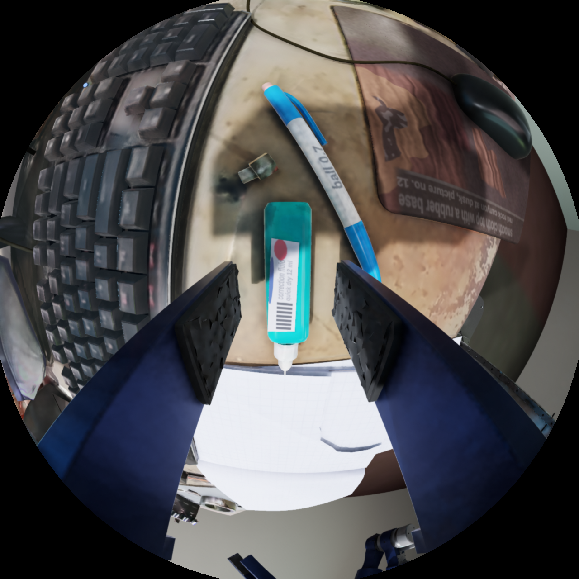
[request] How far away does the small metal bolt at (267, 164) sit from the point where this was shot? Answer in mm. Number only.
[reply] 86
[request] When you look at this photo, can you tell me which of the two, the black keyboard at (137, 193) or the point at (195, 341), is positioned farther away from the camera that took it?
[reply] black keyboard at (137, 193)
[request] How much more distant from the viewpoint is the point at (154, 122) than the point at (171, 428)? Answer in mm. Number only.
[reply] 36
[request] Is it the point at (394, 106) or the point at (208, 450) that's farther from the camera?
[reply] point at (208, 450)
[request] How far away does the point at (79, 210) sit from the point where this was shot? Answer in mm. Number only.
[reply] 68
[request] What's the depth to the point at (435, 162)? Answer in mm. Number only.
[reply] 92
